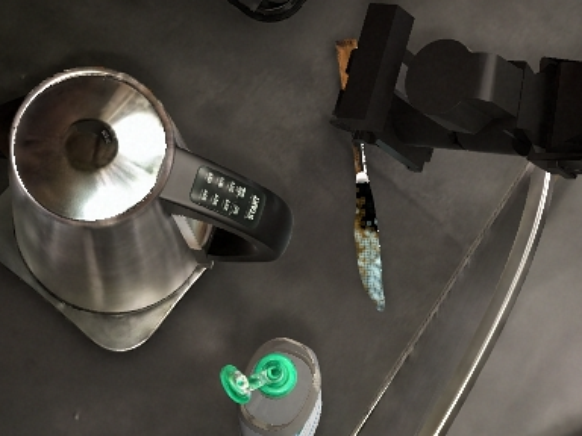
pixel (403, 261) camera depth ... 1.98 m
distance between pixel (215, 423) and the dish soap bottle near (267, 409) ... 0.20 m
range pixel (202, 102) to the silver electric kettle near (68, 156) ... 0.28 m
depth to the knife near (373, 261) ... 1.98 m
